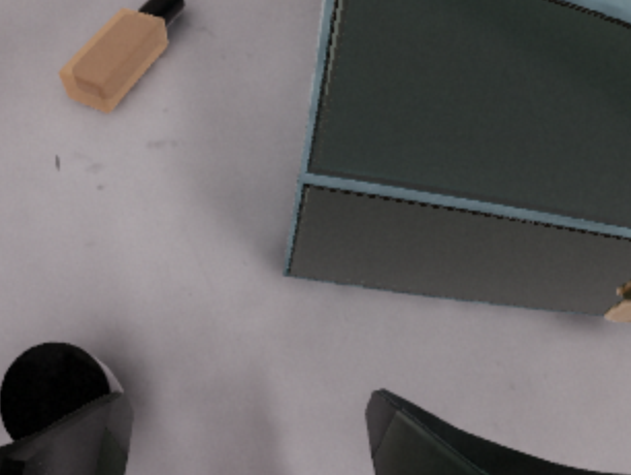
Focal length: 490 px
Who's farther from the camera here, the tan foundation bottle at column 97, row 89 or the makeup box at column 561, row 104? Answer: the tan foundation bottle
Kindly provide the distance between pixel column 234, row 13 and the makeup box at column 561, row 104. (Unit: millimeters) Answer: around 251 mm
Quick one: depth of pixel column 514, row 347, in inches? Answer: around 9 in
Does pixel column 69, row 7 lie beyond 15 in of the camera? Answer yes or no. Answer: no
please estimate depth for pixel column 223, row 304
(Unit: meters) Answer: around 0.21 m
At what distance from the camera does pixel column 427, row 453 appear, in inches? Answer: around 3 in
